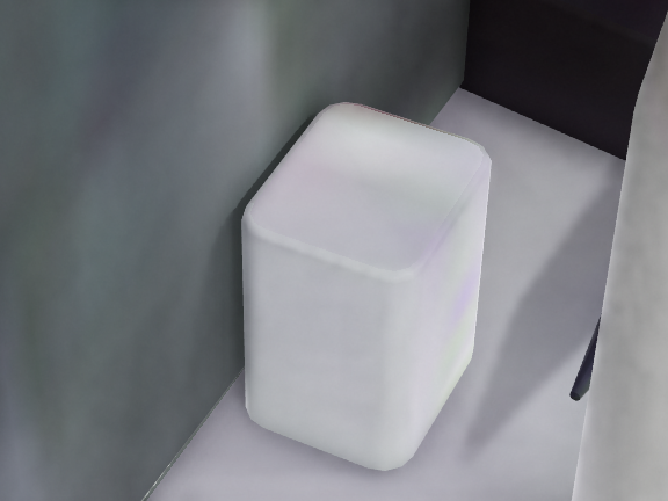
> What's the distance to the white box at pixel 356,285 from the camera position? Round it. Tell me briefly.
Around 0.31 m.
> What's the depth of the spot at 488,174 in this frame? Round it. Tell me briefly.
0.33 m.
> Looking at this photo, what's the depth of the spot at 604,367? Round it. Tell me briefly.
It's about 0.26 m away.
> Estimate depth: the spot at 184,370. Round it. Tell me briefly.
0.33 m.
